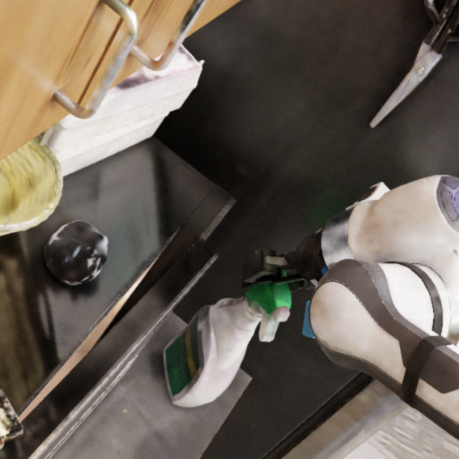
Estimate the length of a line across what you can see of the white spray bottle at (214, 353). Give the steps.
Actual size ≈ 10.0 cm
Edges: (185, 327), (236, 373)
Apparent size = √((236 - 185)² + (373 - 327)²) = 69 px
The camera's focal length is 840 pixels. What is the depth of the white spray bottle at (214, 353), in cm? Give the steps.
Distance = focal length · actual size / apparent size = 840 · 10.0 / 69 = 121.7 cm
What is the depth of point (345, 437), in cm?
128.4
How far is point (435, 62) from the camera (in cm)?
91.8
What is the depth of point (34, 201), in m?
0.841
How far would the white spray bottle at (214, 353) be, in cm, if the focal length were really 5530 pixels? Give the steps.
Distance = focal length · actual size / apparent size = 5530 · 10.0 / 69 = 801.4 cm
